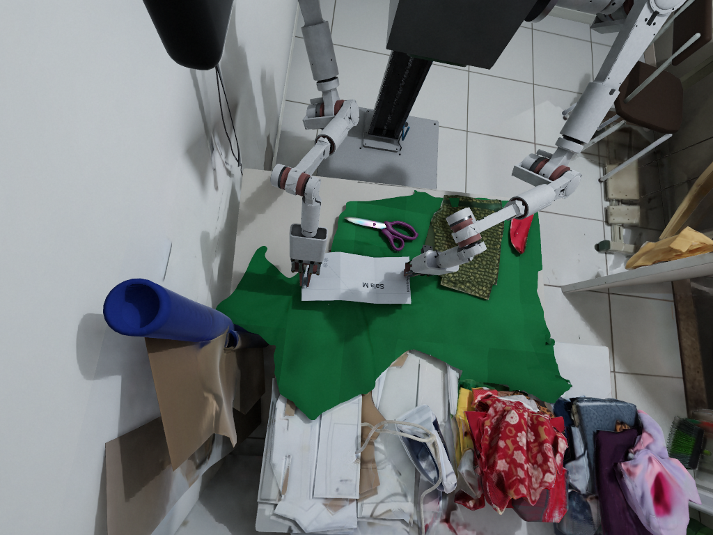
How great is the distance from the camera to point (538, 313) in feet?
3.564

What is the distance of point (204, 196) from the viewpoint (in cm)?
86.2

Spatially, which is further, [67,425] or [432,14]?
[432,14]

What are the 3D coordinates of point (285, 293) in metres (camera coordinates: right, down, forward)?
(-0.201, 0.074, 0.992)

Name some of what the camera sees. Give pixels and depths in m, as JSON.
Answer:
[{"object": "large brown kraft sheet", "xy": [197, 395], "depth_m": 0.639}, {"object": "green fabric", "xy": [439, 316], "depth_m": 1.040}, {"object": "lilac garment", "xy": [654, 502], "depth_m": 0.792}, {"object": "blue fabric roll", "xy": [128, 297], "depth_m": 0.444}, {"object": "chair", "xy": [696, 22], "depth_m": 1.480}, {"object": "red floral print cloth", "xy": [534, 474], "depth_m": 0.815}]

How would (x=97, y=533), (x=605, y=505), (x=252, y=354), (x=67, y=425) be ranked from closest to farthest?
(x=67, y=425) → (x=97, y=533) → (x=605, y=505) → (x=252, y=354)

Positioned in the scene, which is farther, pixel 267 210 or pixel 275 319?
pixel 267 210

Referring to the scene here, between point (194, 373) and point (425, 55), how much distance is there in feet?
2.860

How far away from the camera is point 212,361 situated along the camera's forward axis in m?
0.740

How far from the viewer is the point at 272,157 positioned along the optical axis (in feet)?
6.196

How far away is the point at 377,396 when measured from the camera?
98.4cm

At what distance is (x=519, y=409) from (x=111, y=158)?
98.1 centimetres

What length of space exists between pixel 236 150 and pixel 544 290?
1.822 m

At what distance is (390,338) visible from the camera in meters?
1.008

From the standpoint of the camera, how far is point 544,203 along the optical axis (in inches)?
30.27

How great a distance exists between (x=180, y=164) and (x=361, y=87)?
5.798 feet

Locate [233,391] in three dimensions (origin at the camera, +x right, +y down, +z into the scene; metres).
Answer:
(-0.358, 0.362, 1.023)

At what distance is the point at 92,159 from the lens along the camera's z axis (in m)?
0.432
